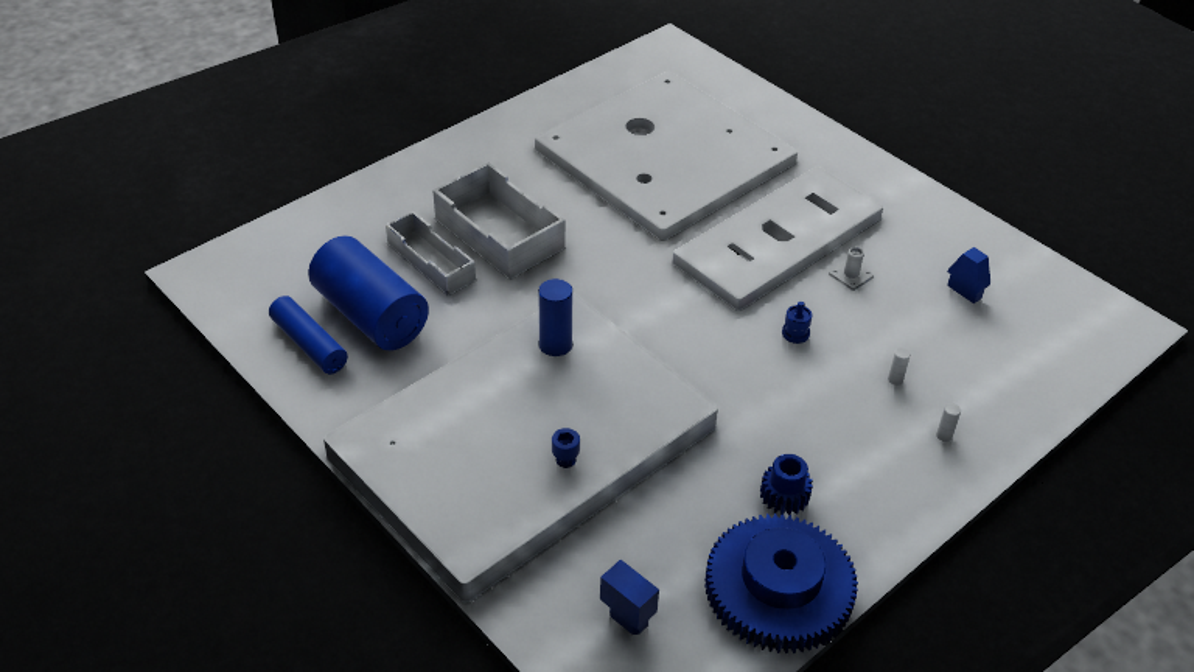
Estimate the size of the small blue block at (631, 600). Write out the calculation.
Physical size ≈ 2.6 cm
Edge pixels: (601, 576), (651, 616)
Size in pixels = √((651 − 601)² + (616 − 576)²) = 64 px
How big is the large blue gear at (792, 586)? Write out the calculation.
Physical size ≈ 6.2 cm
Edge pixels: (707, 565), (854, 602)
Size in pixels = √((854 − 707)² + (602 − 565)²) = 152 px
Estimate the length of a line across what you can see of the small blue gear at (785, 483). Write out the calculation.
Physical size ≈ 2.2 cm
Edge pixels: (762, 479), (811, 489)
Size in pixels = √((811 − 762)² + (489 − 479)²) = 50 px
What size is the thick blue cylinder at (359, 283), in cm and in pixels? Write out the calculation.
Physical size ≈ 6.6 cm
Edge pixels: (320, 247), (416, 336)
Size in pixels = √((416 − 320)² + (336 − 247)²) = 131 px
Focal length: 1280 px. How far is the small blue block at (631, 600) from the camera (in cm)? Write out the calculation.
Depth = focal length × physical size / size in pixels = 1280 × 2.6 / 64 = 52.0 cm
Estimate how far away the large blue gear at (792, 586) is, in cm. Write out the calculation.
Depth = focal length × physical size / size in pixels = 1280 × 6.2 / 152 = 52.2 cm
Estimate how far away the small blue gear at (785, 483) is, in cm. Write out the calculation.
Depth = focal length × physical size / size in pixels = 1280 × 2.2 / 50 = 56.3 cm
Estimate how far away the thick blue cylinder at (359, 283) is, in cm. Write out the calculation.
Depth = focal length × physical size / size in pixels = 1280 × 6.6 / 131 = 64.5 cm
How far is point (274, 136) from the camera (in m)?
0.770
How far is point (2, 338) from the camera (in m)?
0.646
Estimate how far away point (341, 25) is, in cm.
85.9
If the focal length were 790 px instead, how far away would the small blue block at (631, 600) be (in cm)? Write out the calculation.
Depth = focal length × physical size / size in pixels = 790 × 2.6 / 64 = 32.1 cm
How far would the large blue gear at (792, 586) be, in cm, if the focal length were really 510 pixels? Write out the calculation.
Depth = focal length × physical size / size in pixels = 510 × 6.2 / 152 = 20.8 cm
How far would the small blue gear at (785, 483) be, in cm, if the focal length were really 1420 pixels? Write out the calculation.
Depth = focal length × physical size / size in pixels = 1420 × 2.2 / 50 = 62.5 cm
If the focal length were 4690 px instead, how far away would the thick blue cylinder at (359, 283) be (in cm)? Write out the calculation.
Depth = focal length × physical size / size in pixels = 4690 × 6.6 / 131 = 236.3 cm
